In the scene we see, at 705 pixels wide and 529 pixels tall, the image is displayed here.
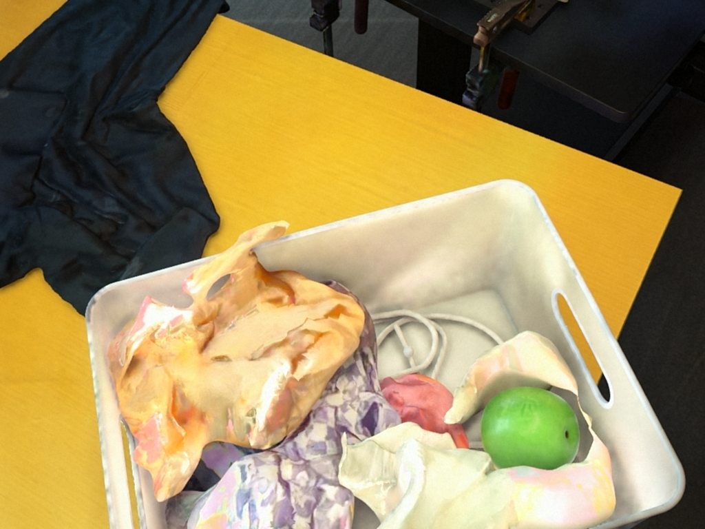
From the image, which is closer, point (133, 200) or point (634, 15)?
point (133, 200)

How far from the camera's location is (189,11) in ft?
3.376

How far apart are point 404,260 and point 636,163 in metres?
1.262

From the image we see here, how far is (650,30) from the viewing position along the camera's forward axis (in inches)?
36.75

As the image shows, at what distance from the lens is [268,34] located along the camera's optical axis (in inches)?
39.60

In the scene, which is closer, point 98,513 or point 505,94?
point 98,513

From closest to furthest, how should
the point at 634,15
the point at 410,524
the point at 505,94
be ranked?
the point at 410,524 < the point at 634,15 < the point at 505,94

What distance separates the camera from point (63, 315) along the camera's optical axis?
0.800 m

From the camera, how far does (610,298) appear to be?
78.5 centimetres

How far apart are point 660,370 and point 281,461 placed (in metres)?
1.142

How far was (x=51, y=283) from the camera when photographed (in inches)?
32.14

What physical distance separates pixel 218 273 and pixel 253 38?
0.491 meters

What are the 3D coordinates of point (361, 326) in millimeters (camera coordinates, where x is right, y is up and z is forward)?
(7, -53, 660)

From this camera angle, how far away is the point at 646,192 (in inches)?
33.51

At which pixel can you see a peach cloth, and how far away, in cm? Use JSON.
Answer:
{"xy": [292, 336], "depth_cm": 62.3}

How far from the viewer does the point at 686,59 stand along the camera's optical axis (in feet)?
3.252

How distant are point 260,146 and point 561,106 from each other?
1011mm

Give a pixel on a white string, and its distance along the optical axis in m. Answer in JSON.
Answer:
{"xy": [421, 317], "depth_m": 0.752}

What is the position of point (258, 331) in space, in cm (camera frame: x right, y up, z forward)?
(-7.6, -5.5, 63.4)
